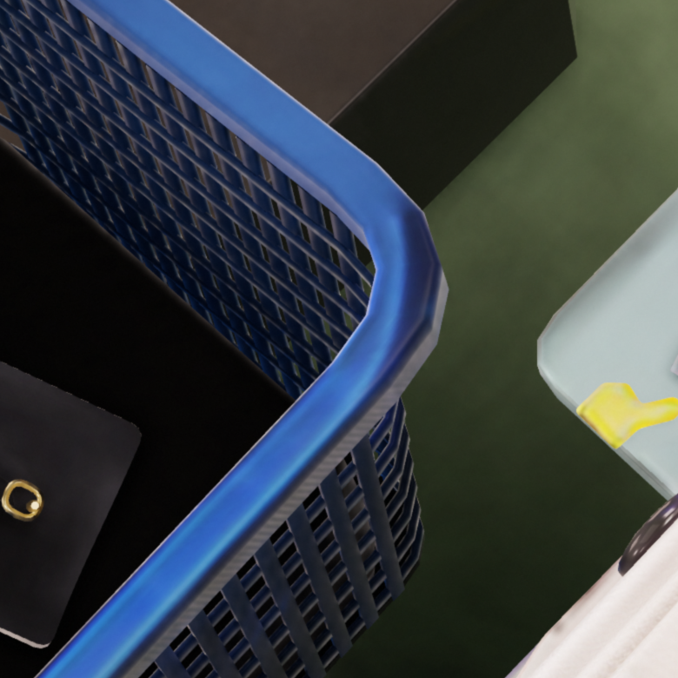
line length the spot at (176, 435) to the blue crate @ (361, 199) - 0.23 m
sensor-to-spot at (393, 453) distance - 1.27 m
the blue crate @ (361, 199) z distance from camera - 1.13 m
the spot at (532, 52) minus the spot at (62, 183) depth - 0.37 m
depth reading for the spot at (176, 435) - 1.32 m
